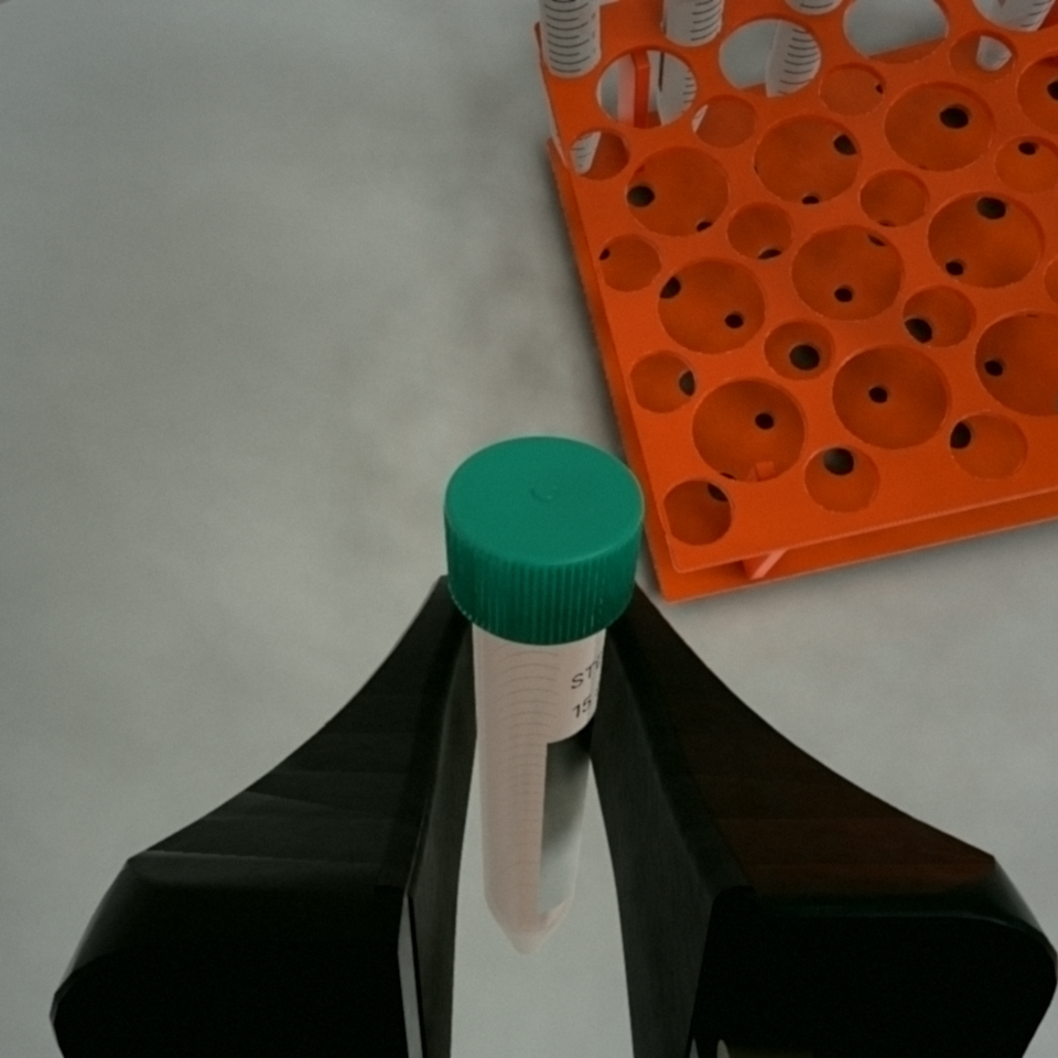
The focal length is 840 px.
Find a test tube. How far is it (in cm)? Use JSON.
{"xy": [515, 735], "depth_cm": 11.0}
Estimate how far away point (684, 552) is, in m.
0.209
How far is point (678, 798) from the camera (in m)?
0.070
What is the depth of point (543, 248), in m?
0.299
